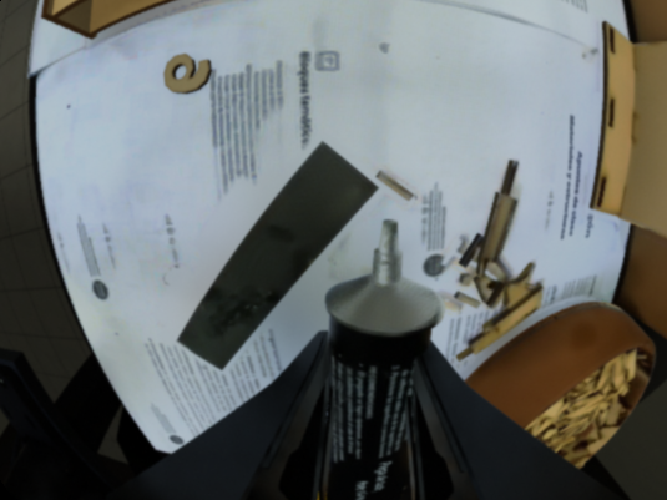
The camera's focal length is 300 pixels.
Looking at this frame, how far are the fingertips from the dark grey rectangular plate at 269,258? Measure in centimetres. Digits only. 4
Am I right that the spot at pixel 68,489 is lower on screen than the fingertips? yes
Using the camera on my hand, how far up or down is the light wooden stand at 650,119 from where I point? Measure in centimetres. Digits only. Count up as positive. +9
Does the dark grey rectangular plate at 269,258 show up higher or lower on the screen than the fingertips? higher
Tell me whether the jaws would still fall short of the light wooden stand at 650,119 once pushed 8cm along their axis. no
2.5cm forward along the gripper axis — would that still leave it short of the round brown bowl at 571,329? no
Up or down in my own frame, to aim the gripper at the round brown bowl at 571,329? down
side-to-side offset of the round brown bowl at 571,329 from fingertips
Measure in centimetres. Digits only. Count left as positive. -9
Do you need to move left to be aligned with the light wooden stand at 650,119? no
